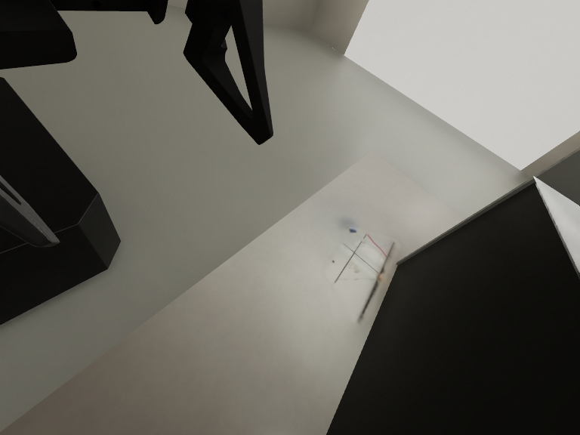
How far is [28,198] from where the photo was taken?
41.4 cm

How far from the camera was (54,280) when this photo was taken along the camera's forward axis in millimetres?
468

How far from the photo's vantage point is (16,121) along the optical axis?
50.6 cm

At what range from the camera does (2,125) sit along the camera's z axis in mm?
487

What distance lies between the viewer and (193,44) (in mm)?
125

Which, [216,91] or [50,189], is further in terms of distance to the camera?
[50,189]

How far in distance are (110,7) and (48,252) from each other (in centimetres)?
51.2

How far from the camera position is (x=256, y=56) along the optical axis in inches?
4.09

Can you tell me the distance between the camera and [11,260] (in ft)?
1.22

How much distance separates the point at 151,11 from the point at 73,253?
1.790 feet

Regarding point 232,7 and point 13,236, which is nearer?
point 232,7

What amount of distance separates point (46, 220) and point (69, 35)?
489 millimetres

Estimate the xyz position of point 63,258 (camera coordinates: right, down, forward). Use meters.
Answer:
(-0.475, 0.086, 0.445)

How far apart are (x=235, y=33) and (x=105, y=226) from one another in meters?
0.61

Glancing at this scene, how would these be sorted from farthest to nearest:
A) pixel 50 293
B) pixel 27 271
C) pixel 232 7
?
pixel 50 293 > pixel 27 271 > pixel 232 7

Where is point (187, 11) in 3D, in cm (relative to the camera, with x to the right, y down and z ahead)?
(-5.5, -11.1, 11.5)

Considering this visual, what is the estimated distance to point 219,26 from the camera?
0.11 meters

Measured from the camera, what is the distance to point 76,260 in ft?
1.56

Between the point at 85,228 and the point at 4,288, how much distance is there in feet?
0.53

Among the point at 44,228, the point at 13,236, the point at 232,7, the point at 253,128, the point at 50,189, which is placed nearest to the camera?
the point at 44,228

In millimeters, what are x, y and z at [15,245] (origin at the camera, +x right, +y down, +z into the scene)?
(-470, 48, 364)

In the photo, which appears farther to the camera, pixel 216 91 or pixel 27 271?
pixel 27 271

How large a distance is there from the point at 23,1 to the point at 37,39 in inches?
0.46
